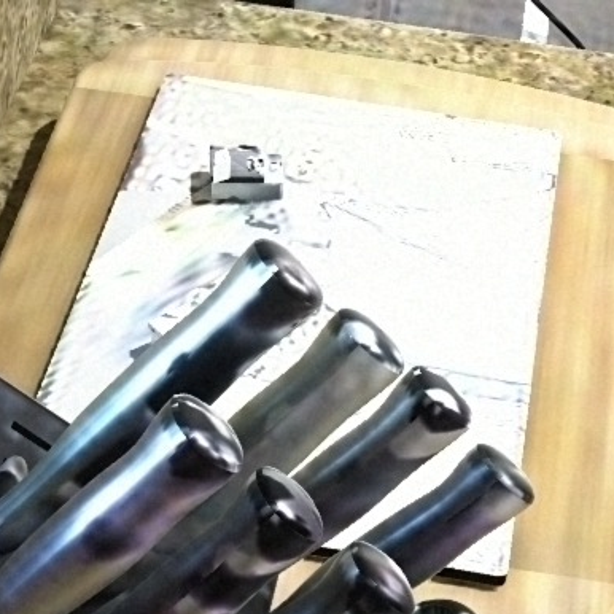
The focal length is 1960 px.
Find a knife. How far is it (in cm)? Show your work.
Pixel: (495, 493)
Endpoints: (427, 493), (470, 546)
Size in the image = sqrt((470 - 427)^2 + (546 - 493)^2) = 68 px
Real size: about 1.8 cm
Depth = focal length * real size / size in the image = 1960 * 1.8 / 68 = 51.9 cm
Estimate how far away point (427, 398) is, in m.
0.46
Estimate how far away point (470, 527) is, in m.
0.48
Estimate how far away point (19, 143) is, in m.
1.00
